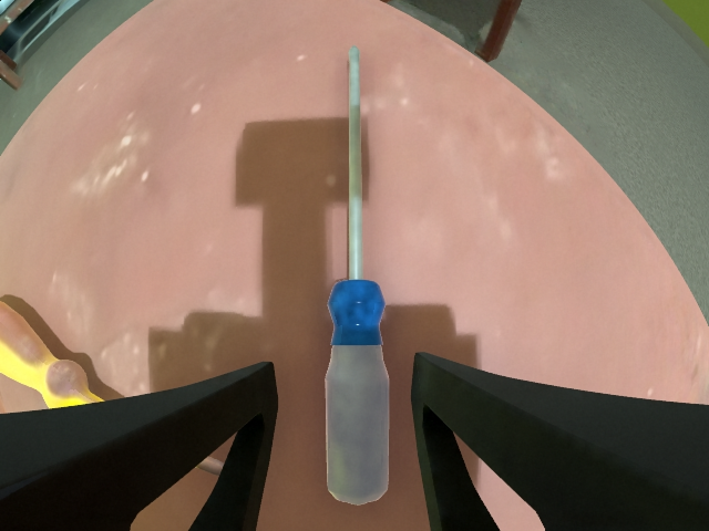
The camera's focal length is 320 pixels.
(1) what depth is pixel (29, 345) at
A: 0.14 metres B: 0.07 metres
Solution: B
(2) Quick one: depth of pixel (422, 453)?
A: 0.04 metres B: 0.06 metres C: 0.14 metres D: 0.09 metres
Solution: B
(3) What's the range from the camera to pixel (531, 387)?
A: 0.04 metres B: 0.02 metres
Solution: A
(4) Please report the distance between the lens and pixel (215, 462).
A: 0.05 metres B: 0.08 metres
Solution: B
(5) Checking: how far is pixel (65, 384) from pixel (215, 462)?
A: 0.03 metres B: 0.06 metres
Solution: B
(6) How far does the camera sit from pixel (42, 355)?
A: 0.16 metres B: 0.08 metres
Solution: B
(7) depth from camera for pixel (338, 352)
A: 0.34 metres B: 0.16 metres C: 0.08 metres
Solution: C
